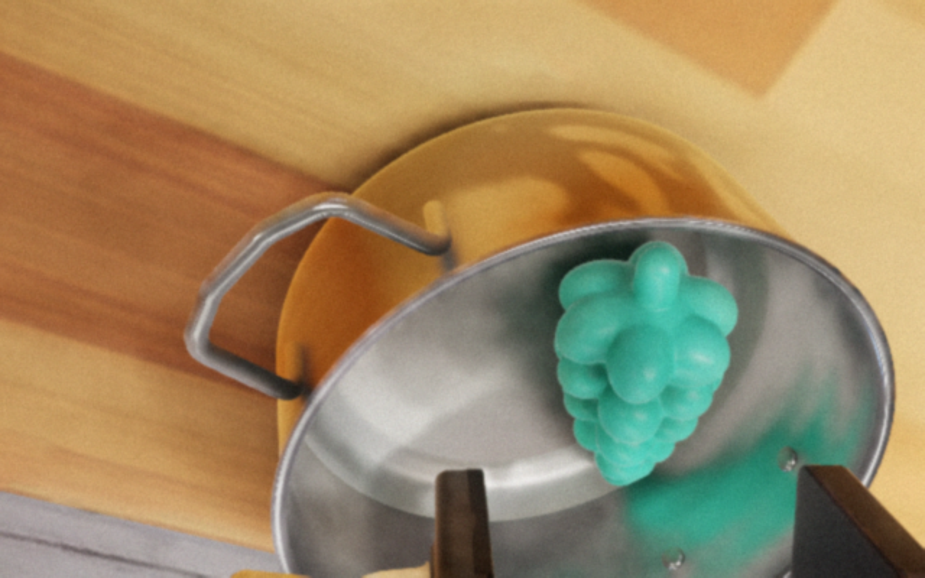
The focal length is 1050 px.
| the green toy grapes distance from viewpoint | 227 millimetres |
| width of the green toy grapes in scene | 39 millimetres |
